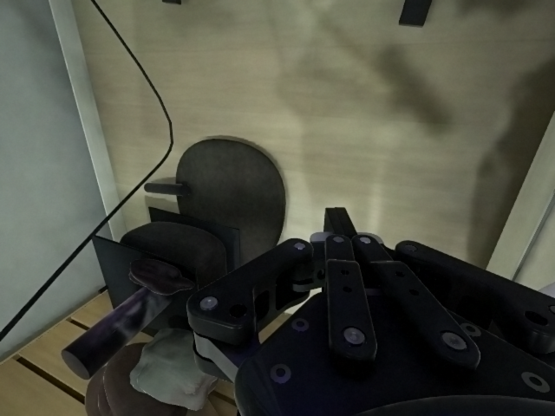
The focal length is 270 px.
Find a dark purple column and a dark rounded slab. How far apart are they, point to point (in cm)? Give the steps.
Dark purple column: pixel (88, 363), depth ≈ 80.5 cm
Dark rounded slab: pixel (247, 191), depth ≈ 116.7 cm
Difference across the image ≈ 69.8 cm
Depth difference = 116.7 − 80.5 = 36.2 cm
Straight-line distance = √(difference across the image² + depth difference²) = √(69.8² + 36.2²) = 78.6 cm
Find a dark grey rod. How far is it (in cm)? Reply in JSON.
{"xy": [169, 188], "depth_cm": 129.3}
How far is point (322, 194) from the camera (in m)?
1.145
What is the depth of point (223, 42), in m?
1.060
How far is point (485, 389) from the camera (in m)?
0.064
